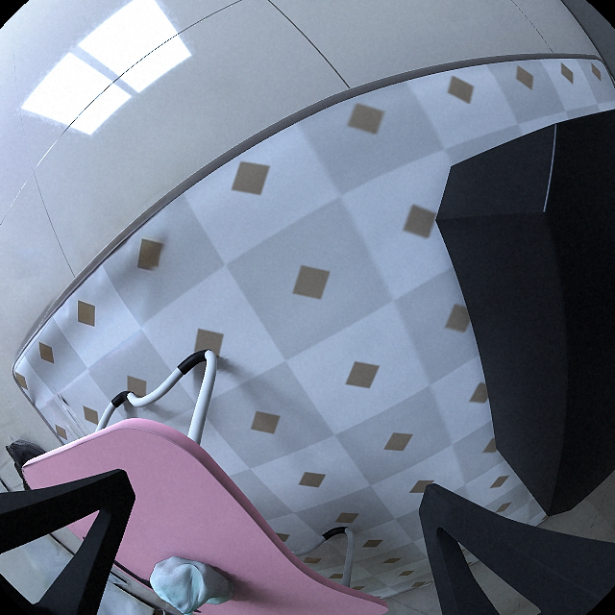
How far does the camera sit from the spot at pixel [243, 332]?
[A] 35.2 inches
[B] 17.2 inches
[B]

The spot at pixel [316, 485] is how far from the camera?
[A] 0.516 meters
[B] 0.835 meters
[A]

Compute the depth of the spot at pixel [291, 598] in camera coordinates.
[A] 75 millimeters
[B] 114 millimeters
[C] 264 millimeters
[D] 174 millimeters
[C]

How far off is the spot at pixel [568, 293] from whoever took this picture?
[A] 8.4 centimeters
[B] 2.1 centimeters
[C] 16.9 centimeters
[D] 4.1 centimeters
[C]

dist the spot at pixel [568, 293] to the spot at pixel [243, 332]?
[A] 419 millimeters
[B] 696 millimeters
[A]

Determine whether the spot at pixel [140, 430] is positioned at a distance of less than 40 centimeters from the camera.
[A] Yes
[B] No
[A]

